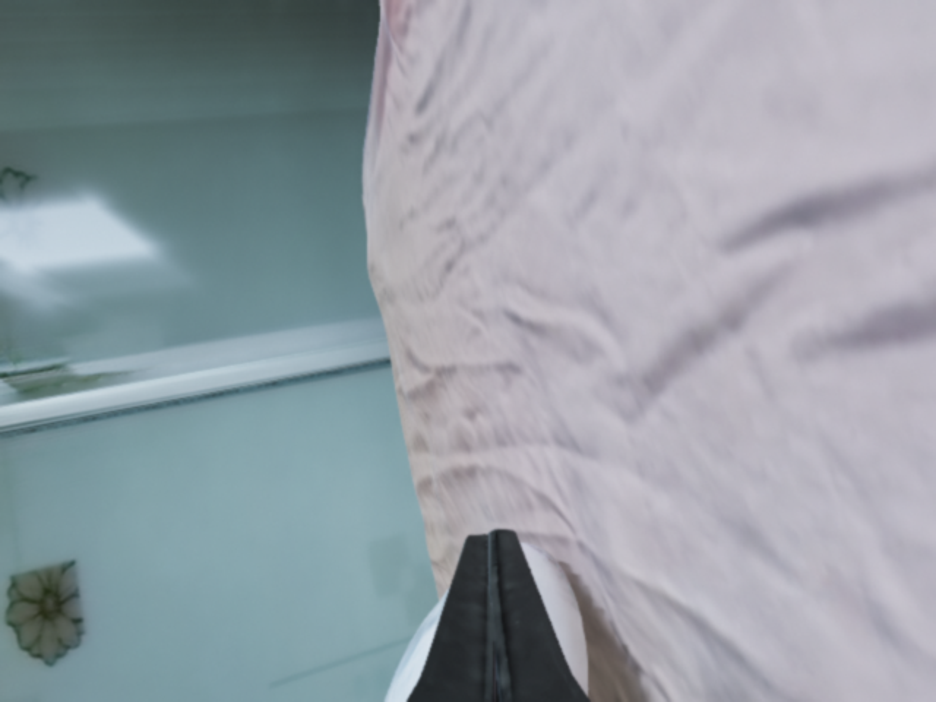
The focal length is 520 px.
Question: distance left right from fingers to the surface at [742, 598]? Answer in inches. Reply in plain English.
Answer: The horizontal offset in the image from the tool tip to the surface at [742, 598] is 2.5 in to the right.

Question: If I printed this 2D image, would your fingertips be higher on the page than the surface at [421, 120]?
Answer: No.

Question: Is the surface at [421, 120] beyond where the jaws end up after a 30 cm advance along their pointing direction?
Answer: no

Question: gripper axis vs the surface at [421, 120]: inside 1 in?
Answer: no

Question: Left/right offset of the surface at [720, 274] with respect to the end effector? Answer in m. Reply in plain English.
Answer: In the left-right direction, the surface at [720, 274] is displaced from the claw by 0.049 m to the right.

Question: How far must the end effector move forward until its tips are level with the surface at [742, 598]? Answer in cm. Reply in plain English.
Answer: To be level with the surface at [742, 598], the gripper must still advance 1.3 cm.

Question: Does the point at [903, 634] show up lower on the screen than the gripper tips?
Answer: Yes.

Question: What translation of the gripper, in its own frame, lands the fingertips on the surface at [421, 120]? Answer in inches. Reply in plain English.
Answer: Measured from the fingertips in the gripper's own frame, the surface at [421, 120] lies 1.3 in to the left, 1.7 in up and 10.0 in forward.

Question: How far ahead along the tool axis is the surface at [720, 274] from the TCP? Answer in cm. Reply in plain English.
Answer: The forward offset of the surface at [720, 274] from the gripper's fingertips along the gripper's axis is 3.8 cm.

